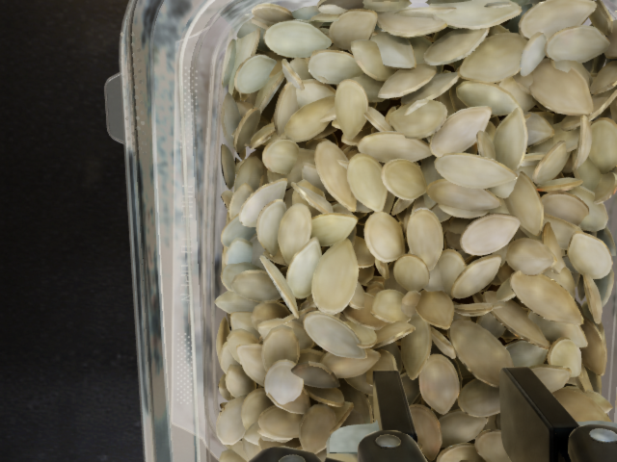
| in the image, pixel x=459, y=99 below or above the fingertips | above |
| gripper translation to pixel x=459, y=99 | right: 0.3 cm, up: 7.7 cm, forward: 2.0 cm |
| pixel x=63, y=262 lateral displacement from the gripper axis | left: 12.7 cm |
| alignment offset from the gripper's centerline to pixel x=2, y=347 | left: 15.2 cm, down: 1.2 cm |
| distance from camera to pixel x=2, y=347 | 23.5 cm |
